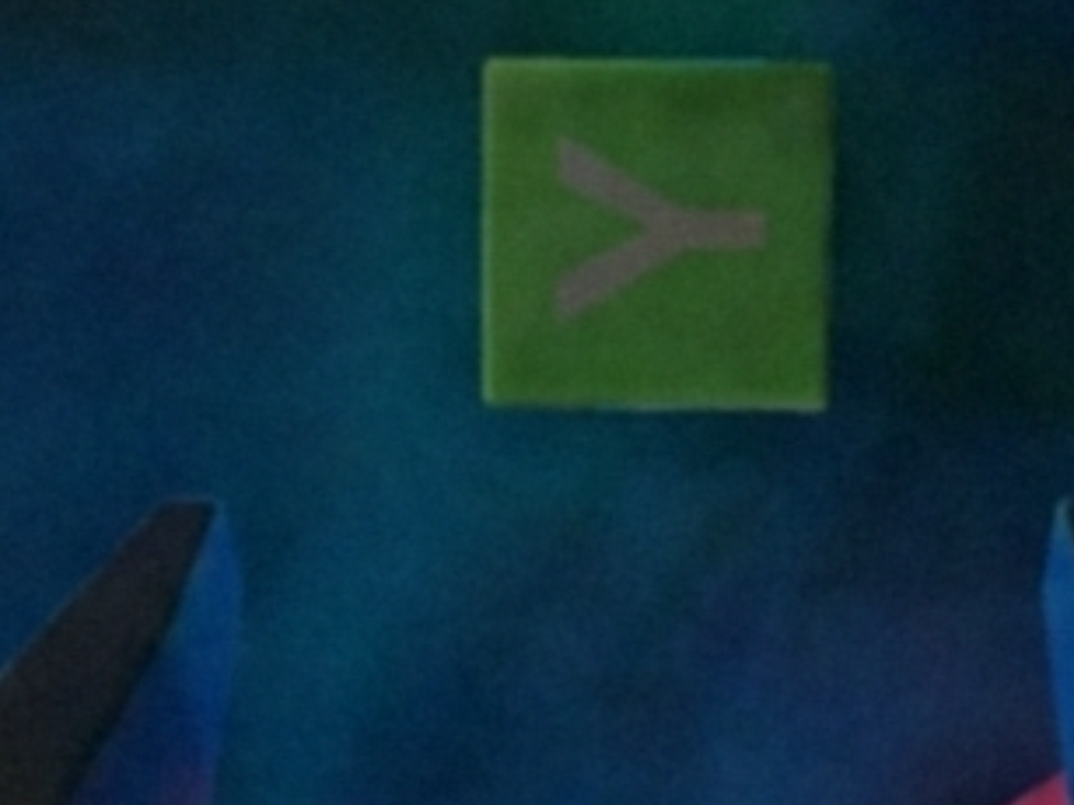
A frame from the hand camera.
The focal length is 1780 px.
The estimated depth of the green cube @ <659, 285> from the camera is six inches.
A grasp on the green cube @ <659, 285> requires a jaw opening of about one inch.
